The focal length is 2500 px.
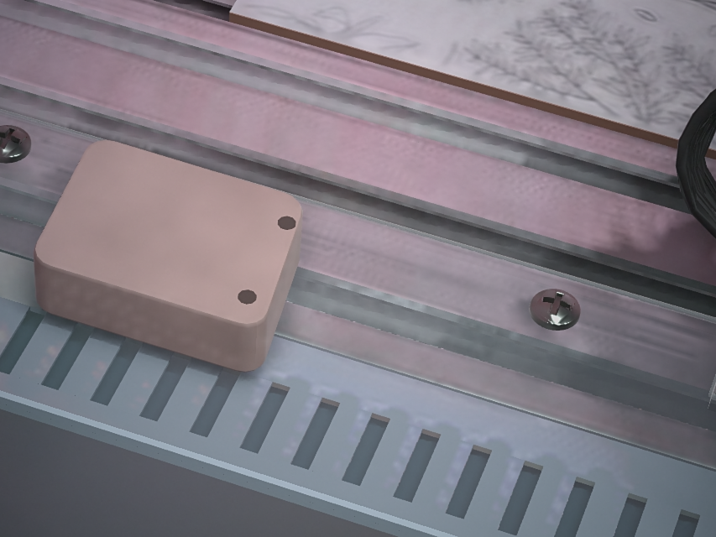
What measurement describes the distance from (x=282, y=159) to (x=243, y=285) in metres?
0.065

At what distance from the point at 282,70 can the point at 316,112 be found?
17mm

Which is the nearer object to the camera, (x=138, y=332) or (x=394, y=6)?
(x=138, y=332)

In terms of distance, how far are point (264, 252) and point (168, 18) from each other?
0.103 m

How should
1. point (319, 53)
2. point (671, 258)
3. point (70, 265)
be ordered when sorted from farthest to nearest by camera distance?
point (319, 53)
point (671, 258)
point (70, 265)

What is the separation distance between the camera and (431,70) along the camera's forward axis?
596 mm

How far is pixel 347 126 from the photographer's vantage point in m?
0.578

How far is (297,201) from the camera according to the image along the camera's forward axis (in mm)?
529

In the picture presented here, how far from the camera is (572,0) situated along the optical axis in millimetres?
616

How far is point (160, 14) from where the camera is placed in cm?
60.0

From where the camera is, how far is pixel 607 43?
606 mm

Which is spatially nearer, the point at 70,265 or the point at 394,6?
the point at 70,265

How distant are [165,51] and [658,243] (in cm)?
13.0

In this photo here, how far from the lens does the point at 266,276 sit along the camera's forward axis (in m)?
0.513

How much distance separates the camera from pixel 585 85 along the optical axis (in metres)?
0.595

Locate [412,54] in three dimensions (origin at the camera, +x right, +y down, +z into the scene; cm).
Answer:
(1.3, -5.1, 59.9)

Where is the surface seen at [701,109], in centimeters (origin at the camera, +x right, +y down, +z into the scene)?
(7.3, -3.4, 53.5)

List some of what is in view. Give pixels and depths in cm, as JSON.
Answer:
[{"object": "small beige block", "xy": [185, 296], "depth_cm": 50.8}]
